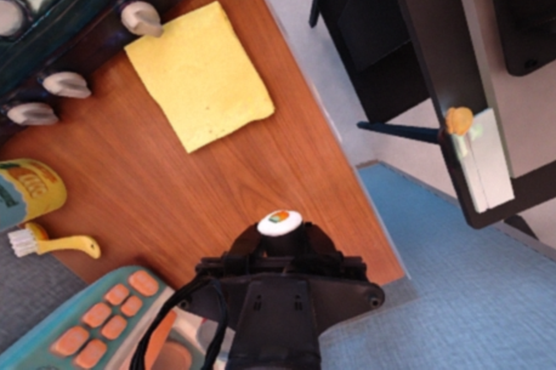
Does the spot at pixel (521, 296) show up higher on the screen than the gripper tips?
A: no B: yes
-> A
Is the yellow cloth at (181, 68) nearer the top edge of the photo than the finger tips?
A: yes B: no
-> A
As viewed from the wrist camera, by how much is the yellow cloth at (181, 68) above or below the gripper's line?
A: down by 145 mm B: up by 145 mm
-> B
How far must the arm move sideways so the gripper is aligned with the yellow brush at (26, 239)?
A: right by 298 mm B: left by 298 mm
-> B
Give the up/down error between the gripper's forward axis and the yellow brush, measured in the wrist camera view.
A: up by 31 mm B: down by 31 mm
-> B
